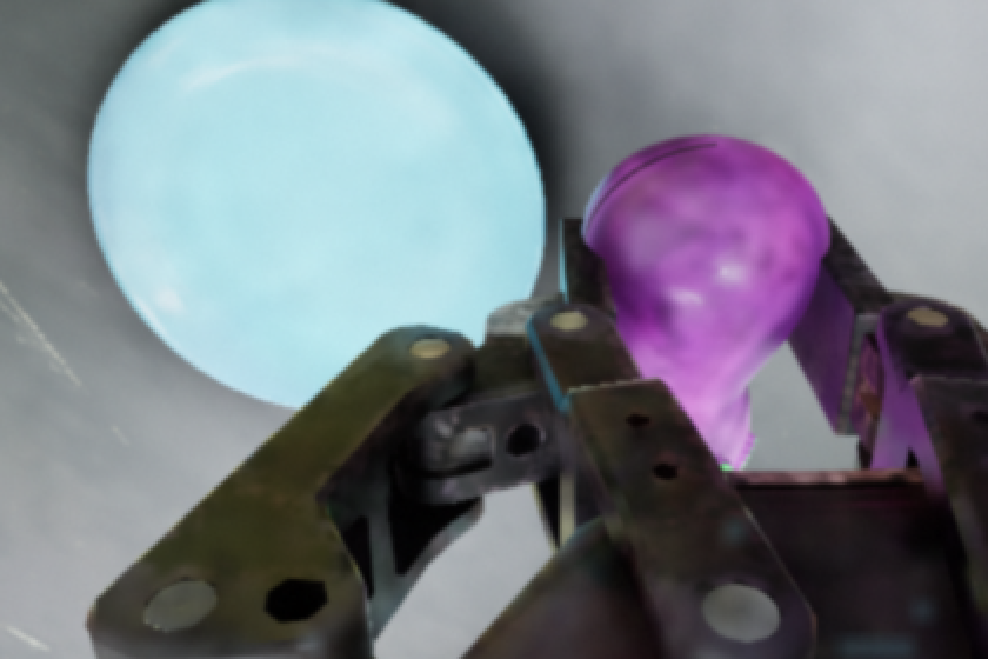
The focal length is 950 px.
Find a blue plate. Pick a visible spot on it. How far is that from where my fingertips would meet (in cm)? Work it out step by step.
Where the fingertips would meet: pixel (689, 266), depth ≈ 17.2 cm
Blue plate: pixel (259, 267), depth ≈ 21.9 cm
Ahead = object depth - fingertip depth = 21.9 - 17.2 = 4.7 cm
Right of the fingertips ≈ -9.1 cm
Down from the fingertips ≈ -0.2 cm
Total distance = sqrt(ahead^2 + right^2 + down^2) = sqrt(4.7^2 + (-9.1)^2 + (-0.2)^2) = 10.2 cm
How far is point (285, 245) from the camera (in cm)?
21.6
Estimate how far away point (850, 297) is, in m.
0.137
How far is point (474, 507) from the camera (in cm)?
12.9
